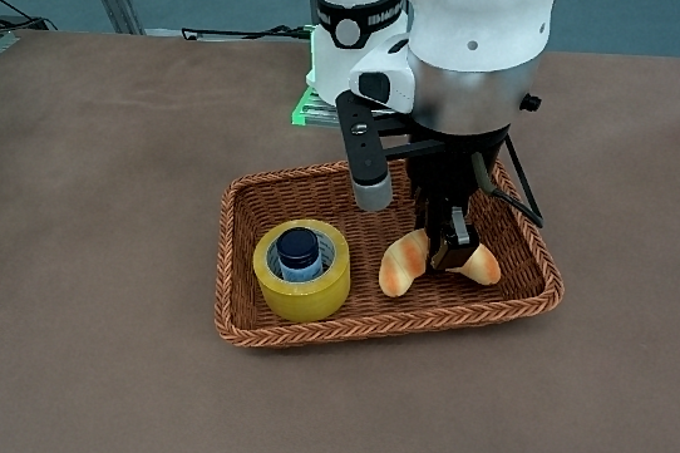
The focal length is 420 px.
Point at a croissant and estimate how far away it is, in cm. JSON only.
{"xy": [405, 251], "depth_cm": 44.9}
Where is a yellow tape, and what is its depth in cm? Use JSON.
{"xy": [280, 300], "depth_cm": 45.2}
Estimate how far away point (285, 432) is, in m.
0.42
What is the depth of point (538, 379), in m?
0.42
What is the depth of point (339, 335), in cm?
39.7
